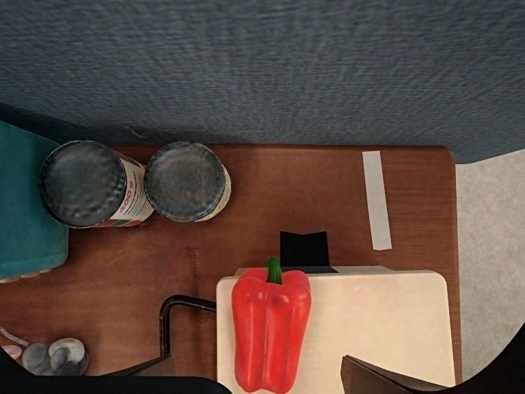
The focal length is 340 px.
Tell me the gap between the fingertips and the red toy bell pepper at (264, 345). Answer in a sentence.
Measured from the fingertips, the red toy bell pepper at (264, 345) is 0.026 meters away.
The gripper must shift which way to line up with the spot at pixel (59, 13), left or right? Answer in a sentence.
Aligning the TCP with the spot at pixel (59, 13) requires a shift to the left.
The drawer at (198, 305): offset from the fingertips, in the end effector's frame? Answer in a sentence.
It's 0.050 meters left, 0.064 meters down and 0.107 meters forward in the gripper's frame.
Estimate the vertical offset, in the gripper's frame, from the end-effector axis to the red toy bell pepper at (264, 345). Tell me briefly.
The gripper should go 0.014 meters down.
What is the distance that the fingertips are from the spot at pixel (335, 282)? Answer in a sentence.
The Euclidean distance from the gripper fingertips to the spot at pixel (335, 282) is 0.085 meters.
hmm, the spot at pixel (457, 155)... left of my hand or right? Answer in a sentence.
In the photo, the spot at pixel (457, 155) is found to the right of the gripper.
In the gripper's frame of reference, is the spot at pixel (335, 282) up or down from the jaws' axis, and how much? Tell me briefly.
Go 0.011 meters down.
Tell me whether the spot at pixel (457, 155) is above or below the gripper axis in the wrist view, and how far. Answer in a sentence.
Aligning the fingers with the spot at pixel (457, 155), as seen in the wrist camera, takes a vertical move of 0.012 meters up.
